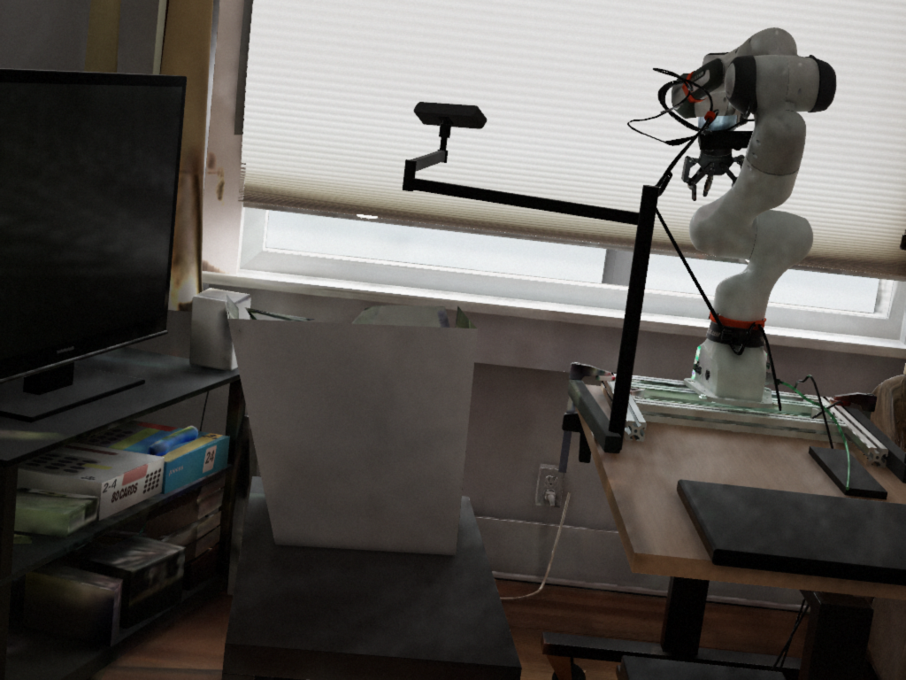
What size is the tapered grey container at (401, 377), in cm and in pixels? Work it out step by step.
True size ≈ 43.0 cm
Edge pixels: (341, 548), (351, 323)
Size in pixels = √((351 - 341)² + (548 - 323)²) = 225 px
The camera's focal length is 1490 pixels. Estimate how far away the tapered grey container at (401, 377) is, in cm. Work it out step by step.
Distance from the camera = focal length × true size / size in pixels = 1490 × 43.0 / 225 = 284.8 cm
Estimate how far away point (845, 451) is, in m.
2.91
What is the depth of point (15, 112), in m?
2.88
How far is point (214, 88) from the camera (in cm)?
369.7
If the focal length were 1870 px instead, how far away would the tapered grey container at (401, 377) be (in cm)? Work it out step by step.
Distance from the camera = focal length × true size / size in pixels = 1870 × 43.0 / 225 = 357.4 cm
